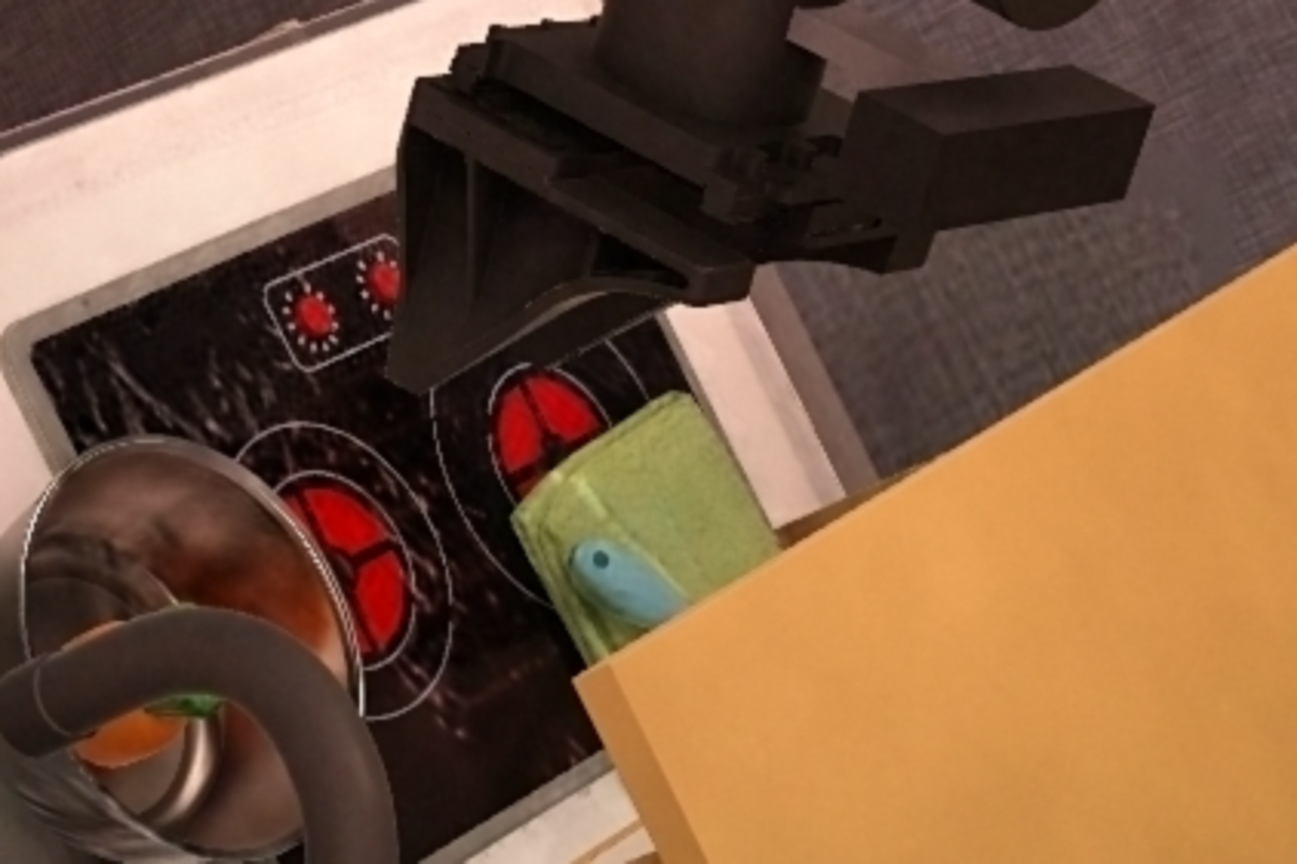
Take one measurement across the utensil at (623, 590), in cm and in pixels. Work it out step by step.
Real span ~ 2.0 cm
Edge pixels: (608, 614), (643, 559)
Span in the image = sqrt((643 - 608)**2 + (614 - 559)**2) = 65 px
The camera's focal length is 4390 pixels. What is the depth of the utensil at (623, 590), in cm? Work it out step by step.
Distance = focal length * real span / span in the image = 4390 * 2.0 / 65 = 135.1 cm
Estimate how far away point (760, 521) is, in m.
1.417
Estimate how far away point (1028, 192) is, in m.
1.023
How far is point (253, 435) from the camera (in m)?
1.277
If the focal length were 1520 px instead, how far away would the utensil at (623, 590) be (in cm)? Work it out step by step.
Distance = focal length * real span / span in the image = 1520 * 2.0 / 65 = 46.8 cm
